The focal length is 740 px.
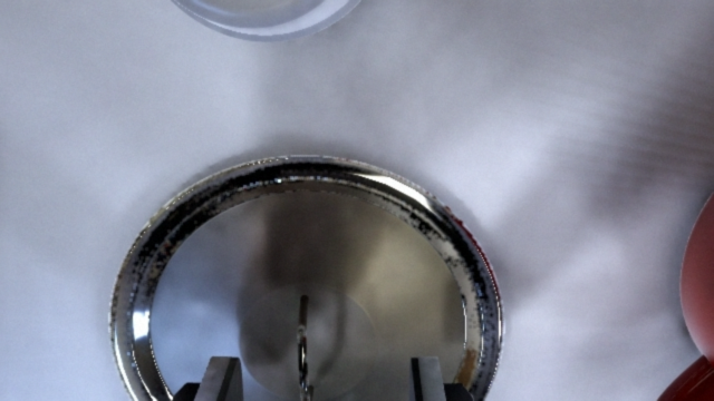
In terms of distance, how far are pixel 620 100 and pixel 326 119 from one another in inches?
2.65

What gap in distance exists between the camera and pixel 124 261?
0.177 meters

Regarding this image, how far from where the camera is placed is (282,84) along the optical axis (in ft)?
0.542

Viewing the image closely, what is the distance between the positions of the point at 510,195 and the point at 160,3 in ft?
0.298

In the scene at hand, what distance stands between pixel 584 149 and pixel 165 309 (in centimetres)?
10.9

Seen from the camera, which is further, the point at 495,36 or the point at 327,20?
the point at 495,36

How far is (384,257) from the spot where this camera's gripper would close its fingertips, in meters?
0.034

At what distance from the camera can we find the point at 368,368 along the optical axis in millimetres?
189

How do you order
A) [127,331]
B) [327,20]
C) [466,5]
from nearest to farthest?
[327,20], [466,5], [127,331]

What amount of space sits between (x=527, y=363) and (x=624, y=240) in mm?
41

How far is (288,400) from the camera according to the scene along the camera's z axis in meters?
0.192

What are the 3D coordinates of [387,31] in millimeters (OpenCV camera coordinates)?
(7, -37, 161)

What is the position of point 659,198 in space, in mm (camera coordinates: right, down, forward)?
(73, 0, 177)

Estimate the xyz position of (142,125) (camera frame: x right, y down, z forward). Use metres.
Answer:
(-0.049, -0.017, 0.168)

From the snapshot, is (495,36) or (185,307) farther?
(185,307)

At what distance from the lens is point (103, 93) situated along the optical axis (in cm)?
16.5

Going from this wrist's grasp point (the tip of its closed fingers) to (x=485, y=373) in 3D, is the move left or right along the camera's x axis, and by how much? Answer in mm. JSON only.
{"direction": "right", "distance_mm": 42}

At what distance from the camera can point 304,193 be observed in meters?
0.174

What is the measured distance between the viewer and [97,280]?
0.183 m

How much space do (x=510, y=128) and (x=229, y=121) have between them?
0.212ft

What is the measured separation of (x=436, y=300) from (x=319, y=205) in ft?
0.127

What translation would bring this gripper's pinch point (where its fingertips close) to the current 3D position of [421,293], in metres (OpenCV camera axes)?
(0.024, -0.021, 0.004)

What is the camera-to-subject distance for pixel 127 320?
18.3 centimetres

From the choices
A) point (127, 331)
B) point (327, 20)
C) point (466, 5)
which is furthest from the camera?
point (127, 331)

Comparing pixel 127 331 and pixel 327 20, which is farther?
pixel 127 331

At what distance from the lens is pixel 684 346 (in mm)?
193
